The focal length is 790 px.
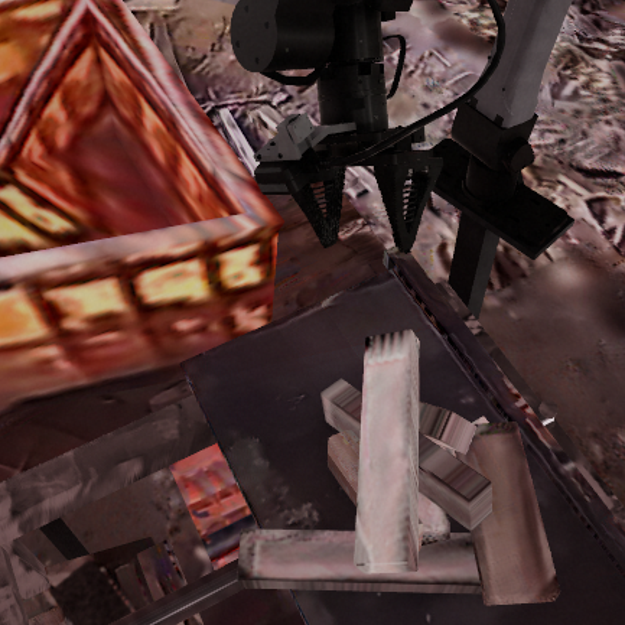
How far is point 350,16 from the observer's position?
2.013 feet

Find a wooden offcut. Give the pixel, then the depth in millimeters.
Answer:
(396, 407), 741 millimeters

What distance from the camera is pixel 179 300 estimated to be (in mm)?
967

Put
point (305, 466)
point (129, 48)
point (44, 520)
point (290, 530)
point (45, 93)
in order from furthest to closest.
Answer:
point (45, 93), point (129, 48), point (44, 520), point (305, 466), point (290, 530)

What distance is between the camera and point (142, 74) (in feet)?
3.504

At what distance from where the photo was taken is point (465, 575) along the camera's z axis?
28.67 inches

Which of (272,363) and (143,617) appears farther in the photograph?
(272,363)

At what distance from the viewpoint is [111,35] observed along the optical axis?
3.731 ft

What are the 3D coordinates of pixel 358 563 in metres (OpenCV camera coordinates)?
(0.039, 0.213, 0.675)

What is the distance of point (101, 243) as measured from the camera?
861 millimetres

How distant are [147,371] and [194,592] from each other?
37.7 cm

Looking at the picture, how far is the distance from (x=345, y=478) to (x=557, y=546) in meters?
0.214

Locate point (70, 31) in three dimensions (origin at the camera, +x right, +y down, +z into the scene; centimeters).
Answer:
(-38.4, -44.6, 122.5)

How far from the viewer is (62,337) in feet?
3.209

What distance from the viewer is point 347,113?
0.633m

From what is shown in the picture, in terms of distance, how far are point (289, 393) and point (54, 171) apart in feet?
2.383

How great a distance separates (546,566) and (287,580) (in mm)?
231

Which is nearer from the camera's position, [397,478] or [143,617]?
[397,478]
